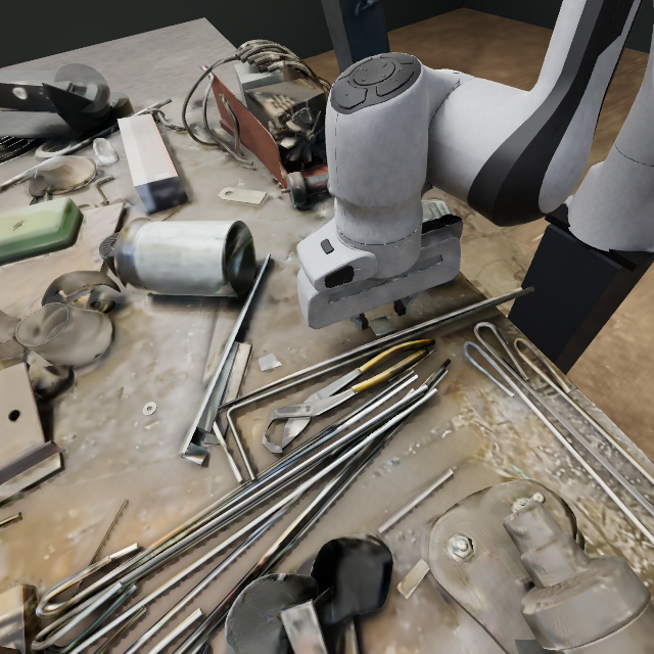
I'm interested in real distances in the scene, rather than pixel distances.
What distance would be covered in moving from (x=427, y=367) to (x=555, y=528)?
232mm

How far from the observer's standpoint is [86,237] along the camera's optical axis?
0.711 meters

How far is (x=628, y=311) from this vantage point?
157.7 cm

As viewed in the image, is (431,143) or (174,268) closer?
(431,143)

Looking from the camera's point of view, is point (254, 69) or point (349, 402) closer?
point (349, 402)

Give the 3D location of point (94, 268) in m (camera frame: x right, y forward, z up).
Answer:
(-0.395, 0.650, 0.100)

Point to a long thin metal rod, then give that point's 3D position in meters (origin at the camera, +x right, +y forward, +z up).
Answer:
[237,497], at (-0.095, 0.405, -0.180)

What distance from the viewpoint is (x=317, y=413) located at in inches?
17.71

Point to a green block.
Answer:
[45, 230]

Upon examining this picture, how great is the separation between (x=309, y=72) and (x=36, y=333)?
68.8 centimetres

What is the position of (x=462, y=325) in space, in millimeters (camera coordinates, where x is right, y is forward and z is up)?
(183, 518, 2)

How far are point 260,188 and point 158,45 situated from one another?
1.115 meters

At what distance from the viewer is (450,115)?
320 millimetres

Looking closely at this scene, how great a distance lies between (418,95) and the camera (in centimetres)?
27.9

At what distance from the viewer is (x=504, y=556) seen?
1.114 feet

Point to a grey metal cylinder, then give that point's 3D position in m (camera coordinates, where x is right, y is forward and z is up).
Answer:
(212,259), at (-0.153, 0.510, 0.090)

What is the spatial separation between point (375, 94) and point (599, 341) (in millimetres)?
1622

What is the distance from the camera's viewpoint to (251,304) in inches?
22.89

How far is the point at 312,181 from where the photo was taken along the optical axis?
69.8 cm

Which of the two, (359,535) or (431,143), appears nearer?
(431,143)
